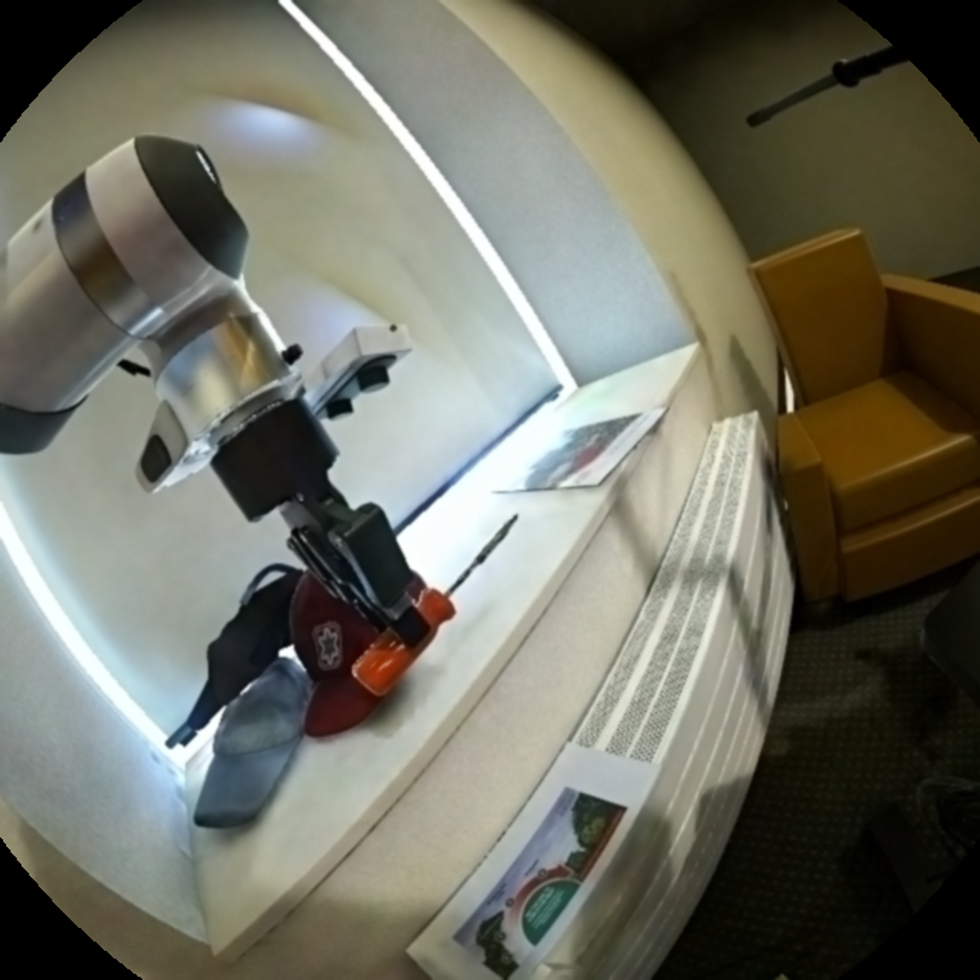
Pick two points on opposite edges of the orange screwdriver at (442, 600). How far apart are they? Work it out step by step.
Actual span ≈ 2.7 cm
Opposite edges: (429, 588), (456, 613)
Apparent span = √((456 − 429)² + (613 − 588)²) = 37 px
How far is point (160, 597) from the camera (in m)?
0.470
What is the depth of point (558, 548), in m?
0.448
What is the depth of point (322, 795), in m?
0.270
